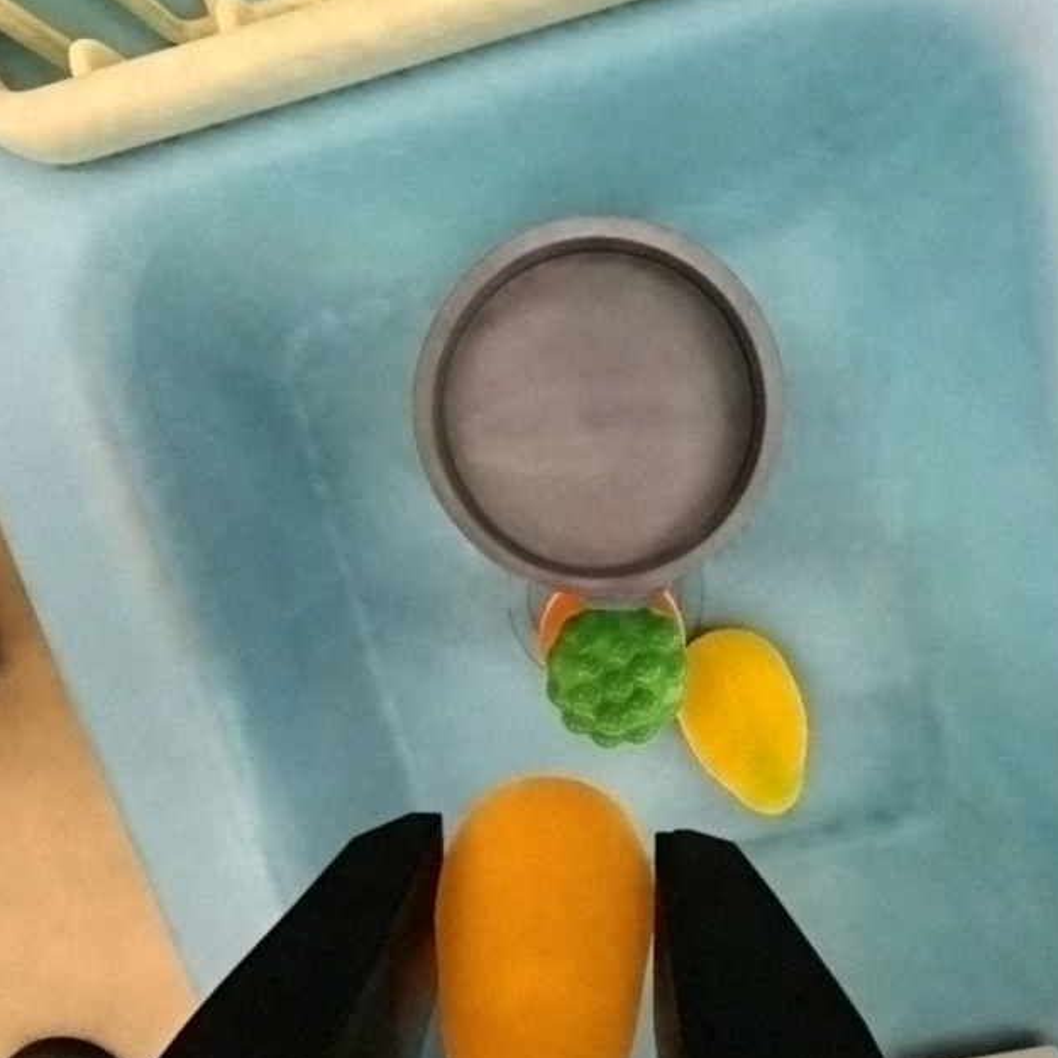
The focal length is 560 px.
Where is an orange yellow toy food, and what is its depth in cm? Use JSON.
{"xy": [566, 970], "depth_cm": 6.0}
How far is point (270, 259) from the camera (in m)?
0.122
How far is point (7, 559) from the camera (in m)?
0.247
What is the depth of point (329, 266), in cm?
12.9
